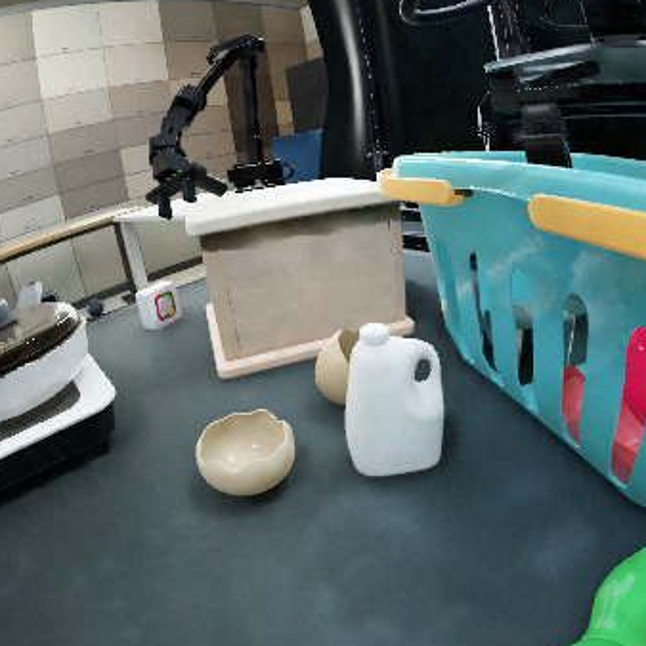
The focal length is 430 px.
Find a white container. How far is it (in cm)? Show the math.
Location: (383, 404)
Endpoints: (346, 399), (442, 399)
Span in pixels = 442 - 346 = 96 px
Physical span ~ 4.2 cm
Depth = focal length * physical span / span in pixels = 430 * 4.2 / 96 = 18.8 cm
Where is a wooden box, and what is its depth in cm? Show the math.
Location: (335, 243)
Endpoints: (210, 291), (403, 248)
Span in pixels = sqrt((403 - 210)**2 + (291 - 248)**2) = 198 px
Physical span ~ 13.5 cm
Depth = focal length * physical span / span in pixels = 430 * 13.5 / 198 = 29.3 cm
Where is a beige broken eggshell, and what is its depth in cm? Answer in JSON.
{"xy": [226, 453], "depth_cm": 21.2}
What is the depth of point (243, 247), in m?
0.266
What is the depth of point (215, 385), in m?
0.290
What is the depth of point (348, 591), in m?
0.139
